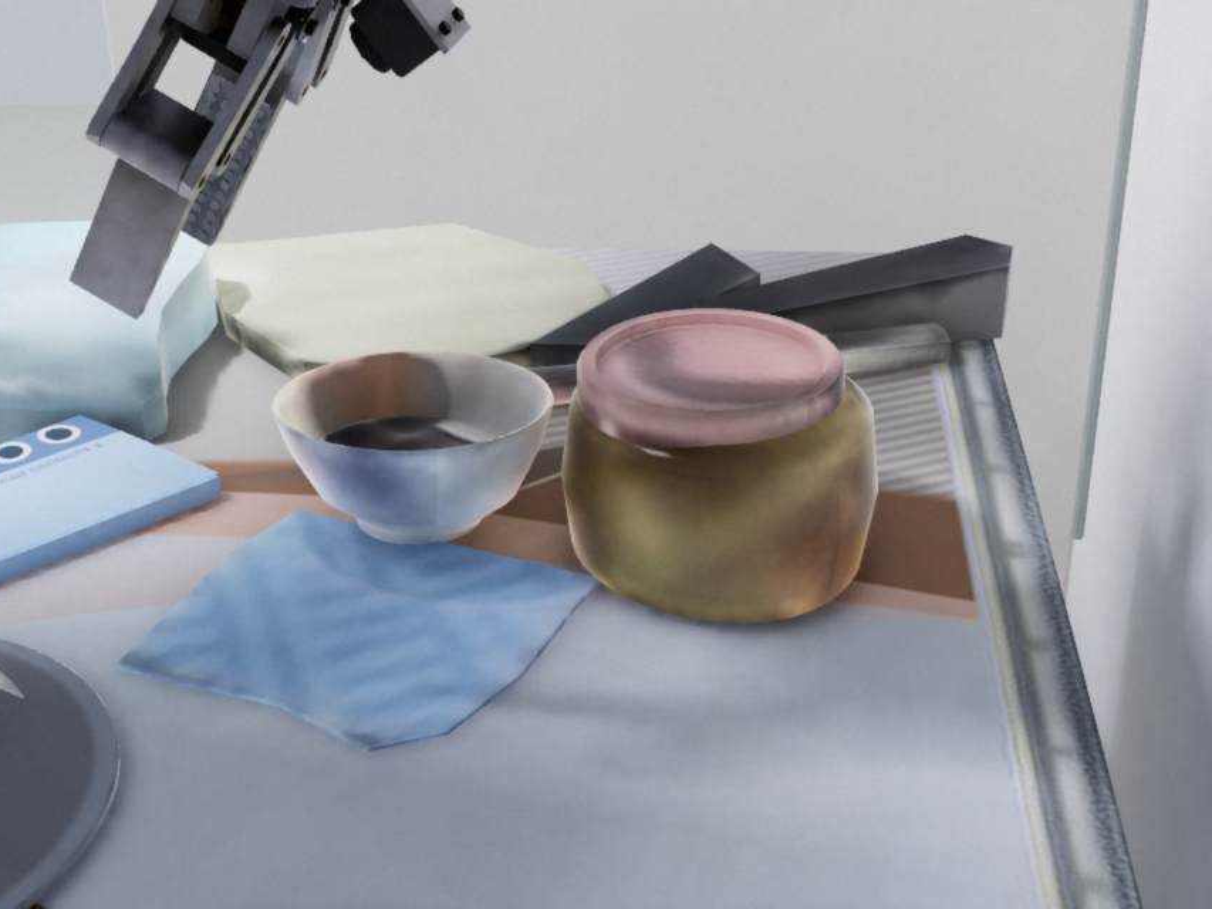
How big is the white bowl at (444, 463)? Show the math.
True span ~ 9.2 cm
Edges: (287, 447), (539, 447)
Span in pixels = 539 - 287 = 252 px
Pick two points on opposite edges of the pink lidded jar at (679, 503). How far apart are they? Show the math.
True span ~ 10.8 cm
Edges: (567, 508), (876, 495)
Span in pixels = sqrt((876 - 567)**2 + (508 - 495)**2) = 309 px
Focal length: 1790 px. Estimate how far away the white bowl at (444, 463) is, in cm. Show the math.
Depth = focal length * true span / span in pixels = 1790 * 9.2 / 252 = 65.3 cm
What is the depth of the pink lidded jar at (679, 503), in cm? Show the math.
Depth = focal length * true span / span in pixels = 1790 * 10.8 / 309 = 62.6 cm
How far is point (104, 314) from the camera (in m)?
0.798
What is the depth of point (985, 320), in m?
0.822
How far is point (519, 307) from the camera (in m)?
0.853
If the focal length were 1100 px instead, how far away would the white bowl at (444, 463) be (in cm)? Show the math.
Depth = focal length * true span / span in pixels = 1100 * 9.2 / 252 = 40.2 cm
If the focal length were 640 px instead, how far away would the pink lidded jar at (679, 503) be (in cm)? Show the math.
Depth = focal length * true span / span in pixels = 640 * 10.8 / 309 = 22.4 cm
